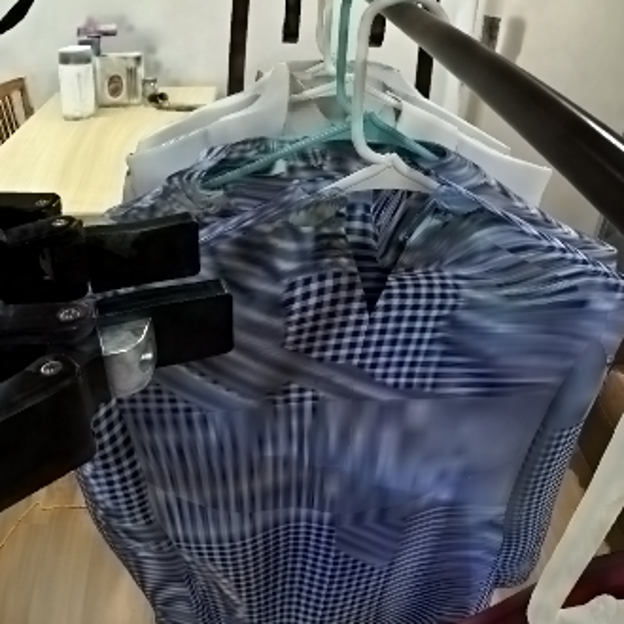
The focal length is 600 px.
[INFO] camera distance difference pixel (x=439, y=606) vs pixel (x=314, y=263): 32 cm.
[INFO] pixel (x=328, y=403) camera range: 45 cm.
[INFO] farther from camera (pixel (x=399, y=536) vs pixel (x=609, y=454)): Pixel (x=399, y=536).
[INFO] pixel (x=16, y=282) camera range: 17 cm.
